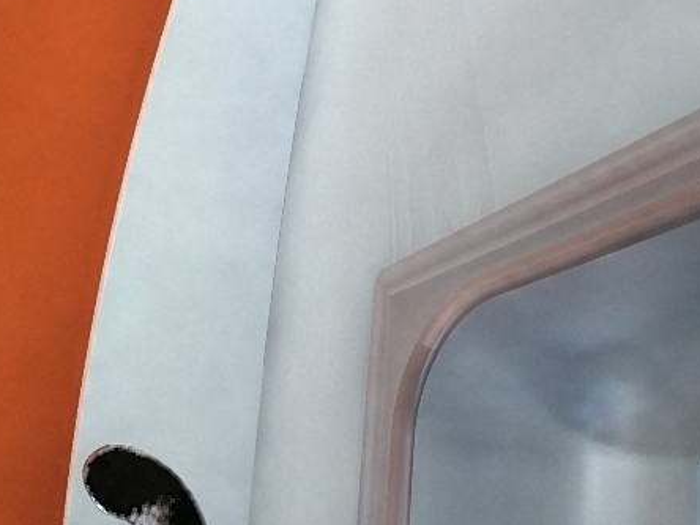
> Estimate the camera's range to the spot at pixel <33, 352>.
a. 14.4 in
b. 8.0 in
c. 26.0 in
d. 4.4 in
a.
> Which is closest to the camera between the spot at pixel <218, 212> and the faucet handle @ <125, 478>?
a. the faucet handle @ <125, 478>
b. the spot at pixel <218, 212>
a.
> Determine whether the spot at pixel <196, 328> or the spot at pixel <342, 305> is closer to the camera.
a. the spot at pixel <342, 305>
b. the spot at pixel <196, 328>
a.
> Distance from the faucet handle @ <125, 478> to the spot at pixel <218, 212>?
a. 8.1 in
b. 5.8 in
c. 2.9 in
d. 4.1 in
a.
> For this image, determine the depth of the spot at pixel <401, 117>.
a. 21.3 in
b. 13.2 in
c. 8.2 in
b.
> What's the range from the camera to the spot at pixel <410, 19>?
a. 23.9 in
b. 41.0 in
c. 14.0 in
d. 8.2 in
c.
